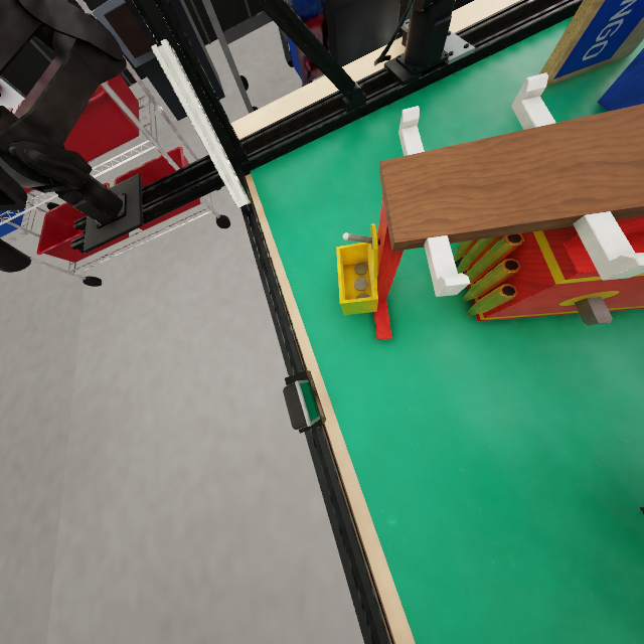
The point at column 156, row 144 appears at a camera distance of 96.3 cm.
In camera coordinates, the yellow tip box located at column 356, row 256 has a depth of 21.3 cm.
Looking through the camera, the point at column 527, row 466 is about 17.2 cm away.
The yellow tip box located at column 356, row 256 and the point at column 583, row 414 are 26.2 cm apart.
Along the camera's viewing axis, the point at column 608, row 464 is 16.3 cm out.
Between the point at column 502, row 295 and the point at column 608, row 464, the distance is 17.4 cm.
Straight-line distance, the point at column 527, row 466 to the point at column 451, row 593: 12.6 cm.
